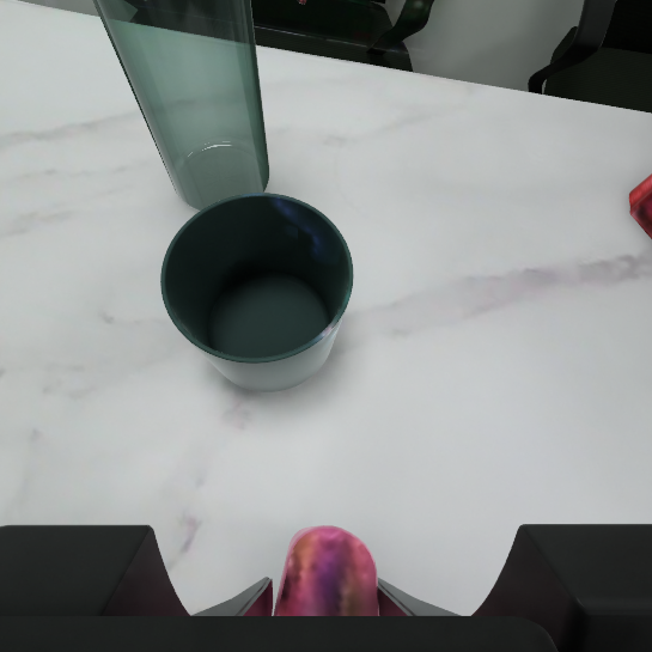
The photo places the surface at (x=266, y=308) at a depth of 28 cm.
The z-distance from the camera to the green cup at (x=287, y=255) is 27 cm.
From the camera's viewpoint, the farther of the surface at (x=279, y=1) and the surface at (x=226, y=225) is the surface at (x=279, y=1).
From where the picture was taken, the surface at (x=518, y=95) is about 37 cm away.
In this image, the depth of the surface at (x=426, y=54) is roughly 110 cm.
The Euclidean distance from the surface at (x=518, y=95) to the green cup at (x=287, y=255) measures 27 cm.
